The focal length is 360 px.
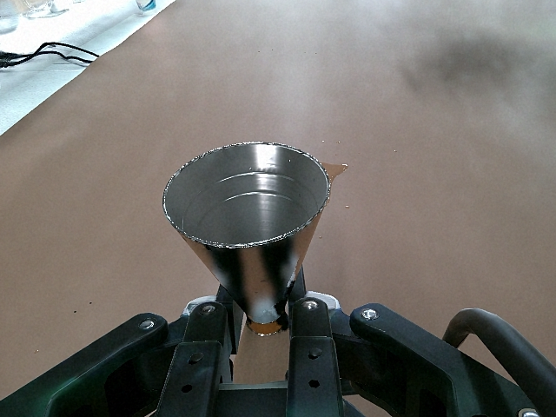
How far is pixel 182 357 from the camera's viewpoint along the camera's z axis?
0.296 feet

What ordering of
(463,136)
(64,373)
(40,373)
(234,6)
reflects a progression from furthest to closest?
(234,6) → (463,136) → (40,373) → (64,373)

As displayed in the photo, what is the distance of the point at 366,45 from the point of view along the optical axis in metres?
0.768

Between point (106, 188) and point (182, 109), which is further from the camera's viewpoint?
point (182, 109)

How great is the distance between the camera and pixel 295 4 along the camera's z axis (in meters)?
1.069

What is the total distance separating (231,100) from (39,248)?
1.176 feet

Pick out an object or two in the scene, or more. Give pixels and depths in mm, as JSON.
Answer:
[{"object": "silver double jigger", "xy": [228, 210], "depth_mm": 127}]

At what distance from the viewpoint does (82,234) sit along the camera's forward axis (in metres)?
0.367

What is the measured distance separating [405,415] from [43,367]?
270 millimetres

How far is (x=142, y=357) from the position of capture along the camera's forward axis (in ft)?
0.361

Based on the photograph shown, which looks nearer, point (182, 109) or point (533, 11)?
point (182, 109)

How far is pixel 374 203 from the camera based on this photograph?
15.11 inches

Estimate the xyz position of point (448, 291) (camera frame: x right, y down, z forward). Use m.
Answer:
(0.141, 0.069, 0.298)

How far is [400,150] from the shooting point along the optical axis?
1.504 ft

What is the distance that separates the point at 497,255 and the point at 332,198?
163 mm

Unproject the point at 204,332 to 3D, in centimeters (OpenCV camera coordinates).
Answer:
(-2.2, 3.7, 10.6)

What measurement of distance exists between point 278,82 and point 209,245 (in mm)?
601

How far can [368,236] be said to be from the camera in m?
0.348
